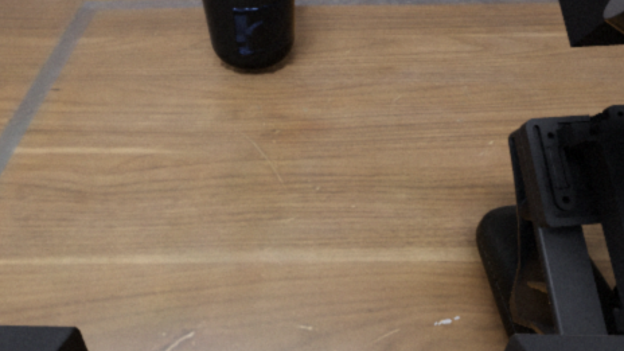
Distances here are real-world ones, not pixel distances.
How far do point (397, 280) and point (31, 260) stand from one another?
26.9 cm

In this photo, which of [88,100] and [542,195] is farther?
[88,100]

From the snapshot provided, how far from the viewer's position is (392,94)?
1.334 ft

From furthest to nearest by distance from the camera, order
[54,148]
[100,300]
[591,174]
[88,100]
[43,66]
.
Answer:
[43,66] > [88,100] > [54,148] > [100,300] > [591,174]

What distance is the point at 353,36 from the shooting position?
0.47 metres

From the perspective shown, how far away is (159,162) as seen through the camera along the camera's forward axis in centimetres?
34.8

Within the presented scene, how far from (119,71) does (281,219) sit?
256mm

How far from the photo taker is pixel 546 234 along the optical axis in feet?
0.60

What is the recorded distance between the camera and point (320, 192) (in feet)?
1.09

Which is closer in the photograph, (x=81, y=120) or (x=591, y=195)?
(x=591, y=195)

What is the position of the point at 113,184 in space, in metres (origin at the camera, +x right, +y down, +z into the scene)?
(-0.168, 0.008, 0.332)

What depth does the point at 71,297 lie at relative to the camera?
10.78 inches

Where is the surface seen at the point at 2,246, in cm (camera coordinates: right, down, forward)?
(-23.5, 5.4, 29.5)

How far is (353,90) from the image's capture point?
1.343ft

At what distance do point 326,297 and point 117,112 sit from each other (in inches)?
10.60

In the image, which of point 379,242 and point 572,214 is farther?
point 379,242

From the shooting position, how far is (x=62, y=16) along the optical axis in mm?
481

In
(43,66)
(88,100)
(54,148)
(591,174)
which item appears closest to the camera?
(591,174)

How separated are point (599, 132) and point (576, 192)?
0.094 ft

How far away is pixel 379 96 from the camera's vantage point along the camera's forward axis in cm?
40.5

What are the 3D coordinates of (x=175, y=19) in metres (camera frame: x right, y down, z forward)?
(-0.166, -0.190, 0.481)

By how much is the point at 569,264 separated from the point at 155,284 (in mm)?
250

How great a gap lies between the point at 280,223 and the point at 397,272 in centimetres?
9.5
